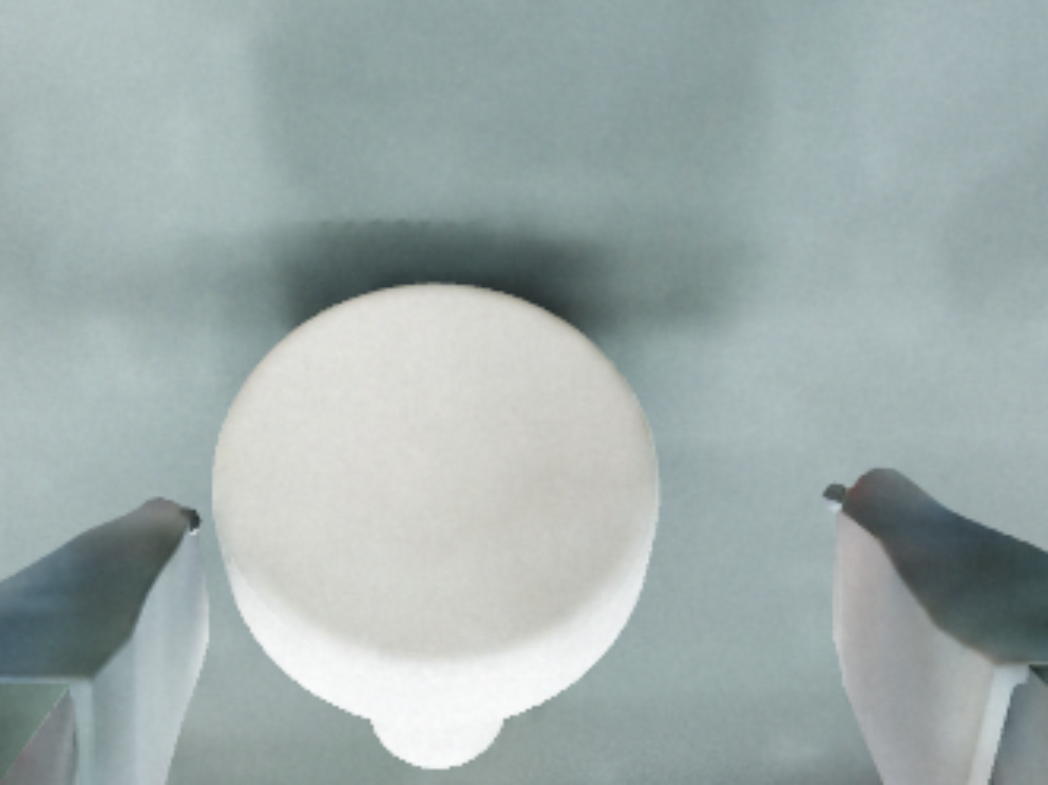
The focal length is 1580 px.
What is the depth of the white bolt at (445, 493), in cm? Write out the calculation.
Actual size ≈ 3.4 cm
Edge pixels: (275, 664), (594, 345)
Size in the image = √((594 − 275)² + (664 − 345)²) = 451 px
Distance = focal length × actual size ÷ size in the image = 1580 × 3.4 ÷ 451 = 11.9 cm
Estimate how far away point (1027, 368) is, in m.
0.138
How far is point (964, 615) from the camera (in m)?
0.094
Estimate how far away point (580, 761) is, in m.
0.189
